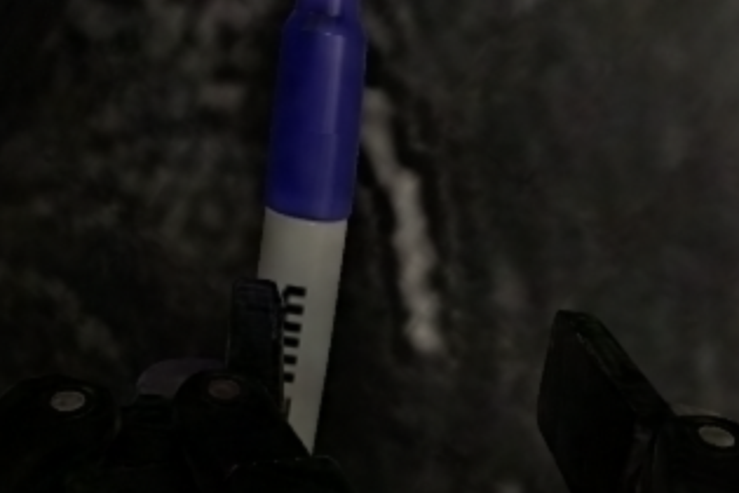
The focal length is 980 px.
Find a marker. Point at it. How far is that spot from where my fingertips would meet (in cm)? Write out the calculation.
Where the fingertips would meet: pixel (406, 340), depth ≈ 17.0 cm
Marker: pixel (329, 118), depth ≈ 21.5 cm
Ahead = object depth - fingertip depth = 21.5 - 17.0 = 4.5 cm
Right of the fingertips ≈ -0.9 cm
Down from the fingertips ≈ -4.1 cm
Total distance = √(ahead² + right² + down²) = √(4.5² + (-0.9)² + (-4.1)²) = 6.2 cm
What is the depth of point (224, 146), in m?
0.242
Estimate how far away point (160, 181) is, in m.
0.247
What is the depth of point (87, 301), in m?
0.257
